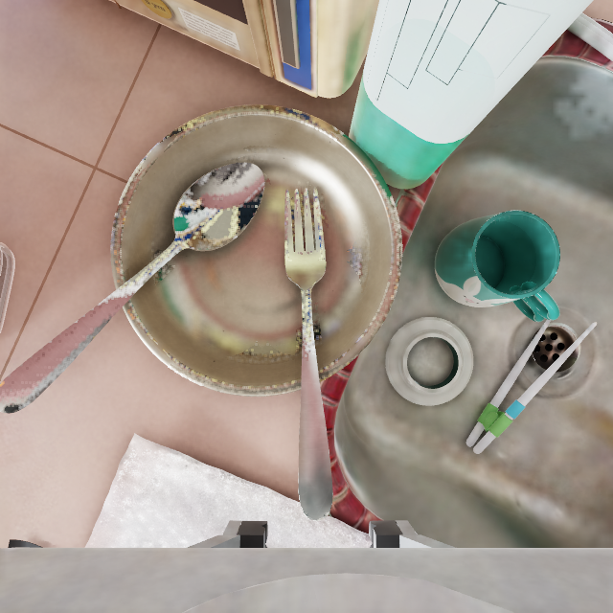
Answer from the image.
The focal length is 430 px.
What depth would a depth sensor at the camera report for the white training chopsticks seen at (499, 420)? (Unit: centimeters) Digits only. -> 39.7
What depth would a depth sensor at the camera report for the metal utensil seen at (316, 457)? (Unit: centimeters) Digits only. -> 22.5
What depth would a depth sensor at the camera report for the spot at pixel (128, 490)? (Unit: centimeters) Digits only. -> 26.0
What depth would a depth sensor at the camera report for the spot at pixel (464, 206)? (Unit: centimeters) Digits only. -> 42.3
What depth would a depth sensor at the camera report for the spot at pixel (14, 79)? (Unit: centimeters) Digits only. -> 27.3
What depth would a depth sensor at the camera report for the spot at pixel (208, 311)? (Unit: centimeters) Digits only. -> 27.1
